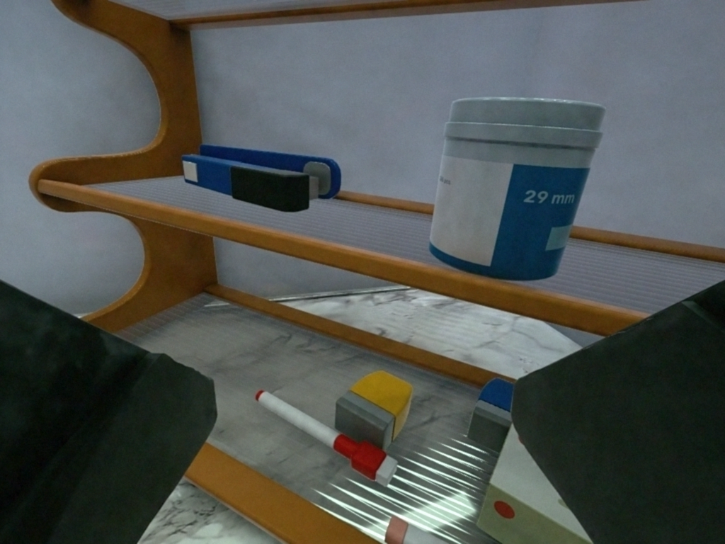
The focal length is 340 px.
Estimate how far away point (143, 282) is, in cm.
33.7
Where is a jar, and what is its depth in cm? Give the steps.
Position in the image: (527, 218)
Opposite edges: (436, 197), (574, 218)
Size in the image = sqrt((574 - 436)^2 + (218 - 197)^2) = 140 px
Actual size ≈ 5.8 cm
Distance from the camera = focal length * actual size / size in the image = 340 * 5.8 / 140 = 14.1 cm
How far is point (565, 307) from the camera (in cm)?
11.8
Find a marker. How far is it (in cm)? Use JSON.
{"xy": [325, 437], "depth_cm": 21.9}
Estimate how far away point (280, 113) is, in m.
0.392
